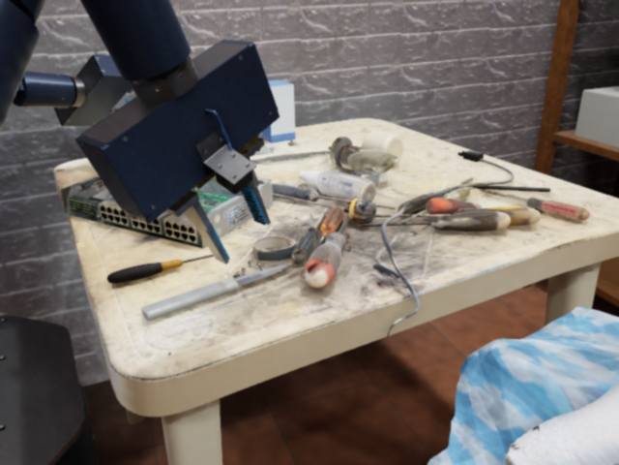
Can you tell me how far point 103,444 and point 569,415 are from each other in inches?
44.77

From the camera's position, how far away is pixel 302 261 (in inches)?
26.49

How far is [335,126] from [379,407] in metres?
0.74

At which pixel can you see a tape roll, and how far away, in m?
(288, 248), 0.691 m

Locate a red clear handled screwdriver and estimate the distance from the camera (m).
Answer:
(536, 203), 0.813 m

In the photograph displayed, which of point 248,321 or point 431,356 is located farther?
point 431,356

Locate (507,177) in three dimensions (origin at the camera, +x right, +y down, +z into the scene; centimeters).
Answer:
(35.8, -9.9, 96.3)

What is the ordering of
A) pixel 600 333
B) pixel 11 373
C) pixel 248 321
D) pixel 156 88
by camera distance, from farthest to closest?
pixel 11 373
pixel 600 333
pixel 248 321
pixel 156 88

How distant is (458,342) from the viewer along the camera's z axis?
1.64 meters

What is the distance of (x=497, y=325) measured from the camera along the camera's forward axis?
1.72m

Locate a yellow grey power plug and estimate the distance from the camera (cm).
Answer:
(364, 209), 77.5 cm

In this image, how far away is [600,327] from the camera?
2.239ft

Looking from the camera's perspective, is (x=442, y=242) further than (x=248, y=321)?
Yes

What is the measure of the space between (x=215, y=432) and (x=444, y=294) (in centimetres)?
30.9

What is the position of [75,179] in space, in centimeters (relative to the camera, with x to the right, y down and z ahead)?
(-44.4, -10.0, 101.1)

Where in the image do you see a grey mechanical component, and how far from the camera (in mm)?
(383, 143), 999 mm

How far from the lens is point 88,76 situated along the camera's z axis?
0.92m

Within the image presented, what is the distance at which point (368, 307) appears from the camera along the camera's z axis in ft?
1.92

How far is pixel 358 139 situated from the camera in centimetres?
123.3

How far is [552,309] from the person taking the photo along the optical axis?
2.935 feet

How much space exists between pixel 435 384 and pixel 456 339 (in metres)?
0.23
